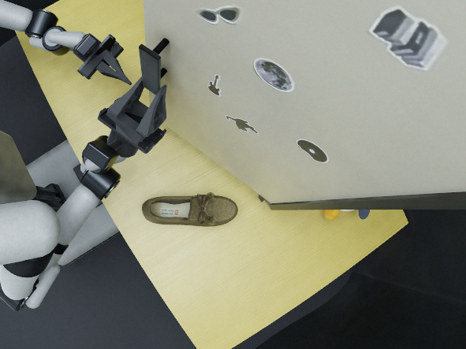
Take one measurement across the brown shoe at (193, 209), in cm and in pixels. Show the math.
Real span: about 25.2 cm
Edges: (142, 209), (238, 209)
Span in the image = 238 - 142 = 96 px
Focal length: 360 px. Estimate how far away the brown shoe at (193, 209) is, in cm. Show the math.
Distance from the camera = focal length * real span / span in the image = 360 * 25.2 / 96 = 94.5 cm
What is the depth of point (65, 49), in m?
0.648
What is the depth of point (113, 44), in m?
0.674
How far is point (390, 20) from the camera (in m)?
0.179
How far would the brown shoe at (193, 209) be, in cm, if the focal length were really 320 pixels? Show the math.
Distance from the camera = focal length * real span / span in the image = 320 * 25.2 / 96 = 84.0 cm
